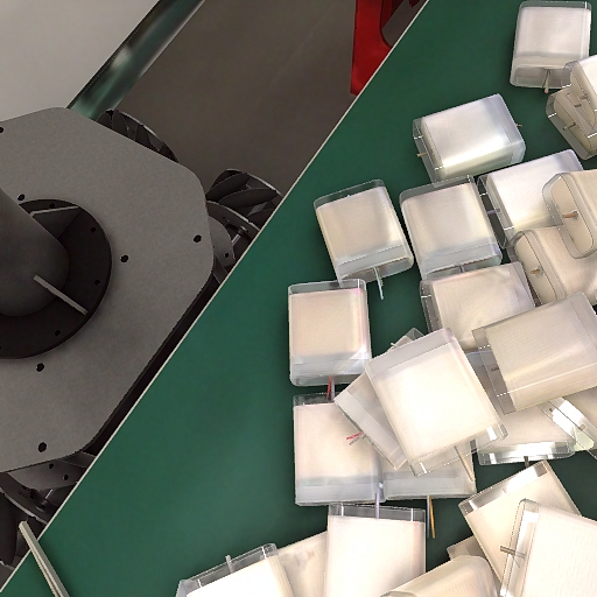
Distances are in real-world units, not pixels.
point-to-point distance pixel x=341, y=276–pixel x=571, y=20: 8.2 inches
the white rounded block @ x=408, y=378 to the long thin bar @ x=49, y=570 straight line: 7.8 inches
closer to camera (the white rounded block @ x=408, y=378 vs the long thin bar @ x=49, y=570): The white rounded block
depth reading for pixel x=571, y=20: 14.3 inches
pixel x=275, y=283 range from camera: 13.7 inches
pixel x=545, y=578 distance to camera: 8.9 inches
